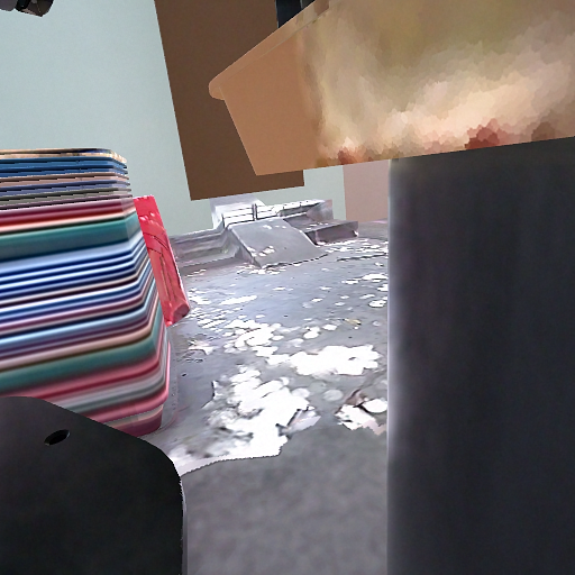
Q: Relative to the camera, is the surface at x=394, y=124 nearer than the surface at x=103, y=315? Return a boolean.
A: True
Q: How far back from the lens is the surface at x=490, y=297? Use millimetres. Just the number.
A: 179
Q: Along the viewing direction, how far away is the surface at x=540, y=502? Use millimetres. Just the number.
A: 188
